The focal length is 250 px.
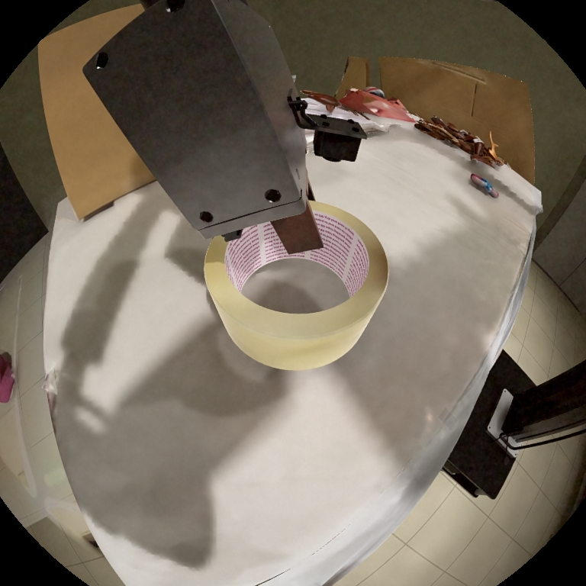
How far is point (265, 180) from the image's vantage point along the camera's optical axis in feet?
0.23

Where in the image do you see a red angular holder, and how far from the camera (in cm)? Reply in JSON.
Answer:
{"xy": [365, 101], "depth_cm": 60.8}

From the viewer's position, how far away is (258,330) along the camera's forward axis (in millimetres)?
109

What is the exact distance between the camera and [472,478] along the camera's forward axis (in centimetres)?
42.2

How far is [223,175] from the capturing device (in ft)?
0.23

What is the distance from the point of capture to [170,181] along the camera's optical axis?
7.0 cm

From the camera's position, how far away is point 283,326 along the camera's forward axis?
0.11m

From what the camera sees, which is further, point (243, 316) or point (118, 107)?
point (243, 316)

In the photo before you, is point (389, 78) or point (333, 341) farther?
point (389, 78)

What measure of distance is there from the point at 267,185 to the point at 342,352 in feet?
0.35

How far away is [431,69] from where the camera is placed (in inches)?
23.31

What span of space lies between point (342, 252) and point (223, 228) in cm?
10.5

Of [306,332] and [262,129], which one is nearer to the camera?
[262,129]

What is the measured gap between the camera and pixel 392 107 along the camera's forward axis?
629 mm

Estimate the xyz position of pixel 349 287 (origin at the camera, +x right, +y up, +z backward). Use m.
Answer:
(0.042, 0.004, -0.179)

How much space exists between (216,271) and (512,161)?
1.18 meters

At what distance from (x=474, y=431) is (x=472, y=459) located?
0.288 ft

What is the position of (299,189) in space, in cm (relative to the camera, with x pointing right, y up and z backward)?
(0.2, 3.4, -7.7)
